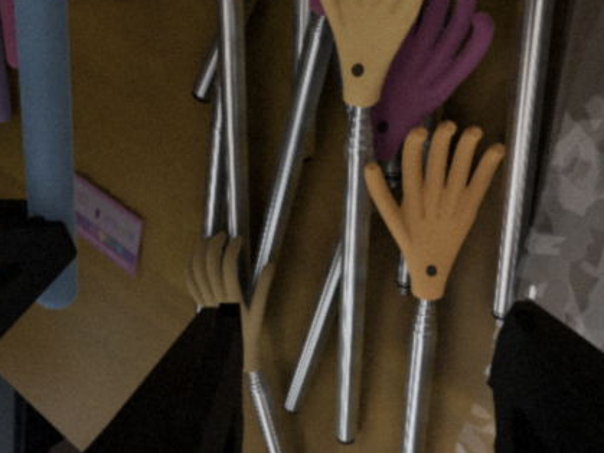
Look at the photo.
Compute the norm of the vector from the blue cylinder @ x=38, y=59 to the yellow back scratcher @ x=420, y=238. Around 0.127 m.
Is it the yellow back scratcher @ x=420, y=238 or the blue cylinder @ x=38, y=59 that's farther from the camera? The yellow back scratcher.
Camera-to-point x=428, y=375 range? Around 0.237 m.
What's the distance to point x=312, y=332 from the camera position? Around 0.264 m.
